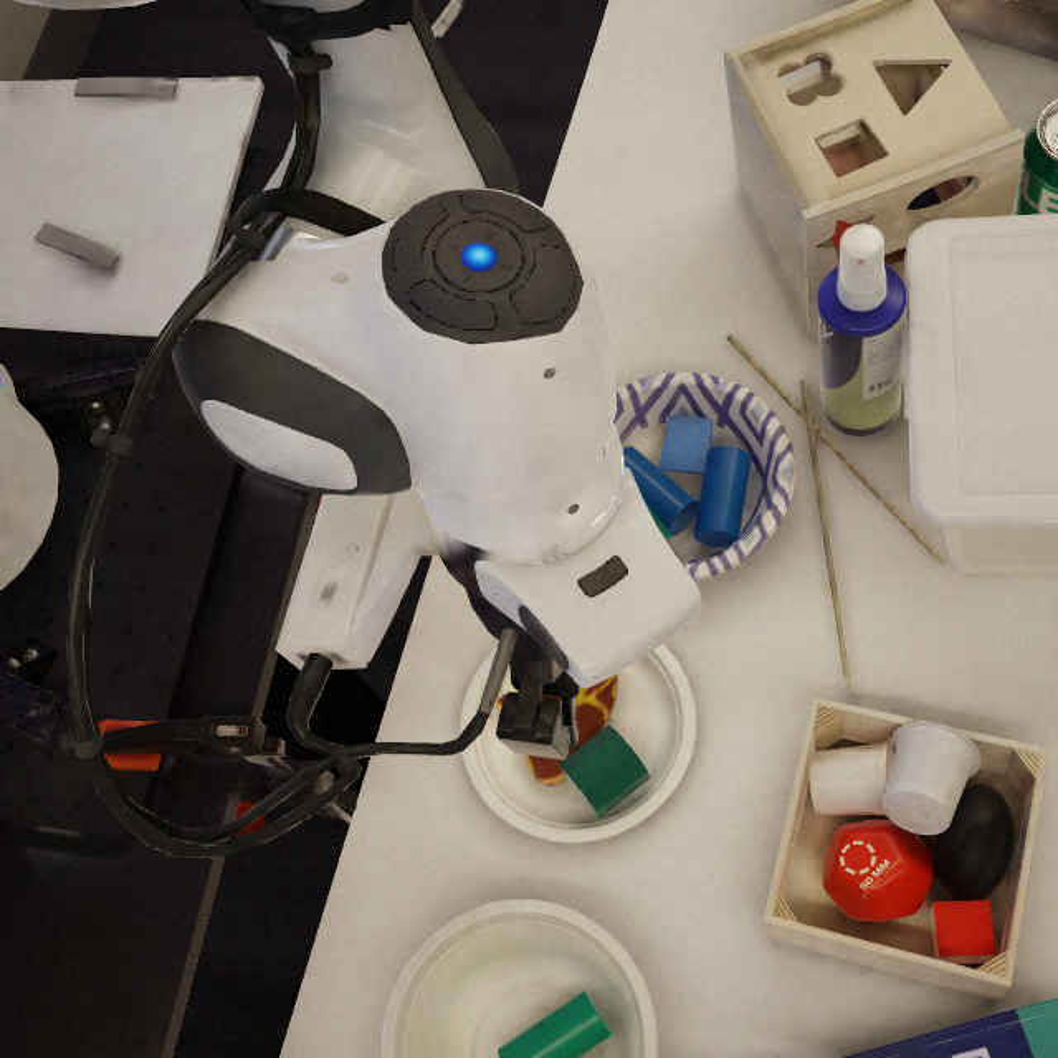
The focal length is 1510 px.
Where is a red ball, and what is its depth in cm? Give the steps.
Pixel: (870, 878)
Opposite edges: (823, 871), (931, 871)
Apparent size = 931 − 823 = 108 px
Real size ≈ 6.0 cm
Distance from the camera = focal length × real size / apparent size = 1510 × 6.0 / 108 = 83.9 cm
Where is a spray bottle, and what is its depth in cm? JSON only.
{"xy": [870, 377], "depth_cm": 91.5}
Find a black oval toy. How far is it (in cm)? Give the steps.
Pixel: (986, 847)
Opposite edges: (972, 783), (972, 900)
Apparent size = 900 − 783 = 117 px
Real size ≈ 6.4 cm
Distance from the camera = focal length × real size / apparent size = 1510 × 6.4 / 117 = 82.6 cm
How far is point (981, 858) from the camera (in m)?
0.822
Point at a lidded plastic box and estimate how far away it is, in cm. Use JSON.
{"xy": [1022, 541], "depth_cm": 87.5}
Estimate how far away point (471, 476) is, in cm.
56.9
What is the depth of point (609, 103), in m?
1.143
